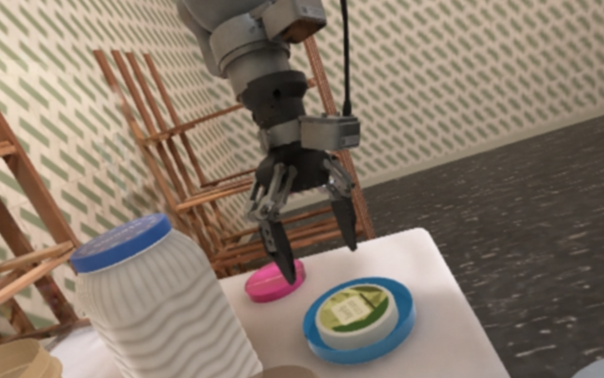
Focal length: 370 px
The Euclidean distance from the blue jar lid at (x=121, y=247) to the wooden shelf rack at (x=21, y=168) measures 42.5 cm.
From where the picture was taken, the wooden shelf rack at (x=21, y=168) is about 61.0 cm away.
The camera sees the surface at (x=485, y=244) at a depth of 130.4 cm.
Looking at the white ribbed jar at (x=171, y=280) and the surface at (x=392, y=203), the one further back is the surface at (x=392, y=203).
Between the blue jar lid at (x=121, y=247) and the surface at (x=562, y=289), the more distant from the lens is the surface at (x=562, y=289).
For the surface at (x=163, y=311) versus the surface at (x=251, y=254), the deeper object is the surface at (x=251, y=254).
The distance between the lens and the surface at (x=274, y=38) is 33.4 cm.
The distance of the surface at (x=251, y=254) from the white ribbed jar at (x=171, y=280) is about 86.8 cm.
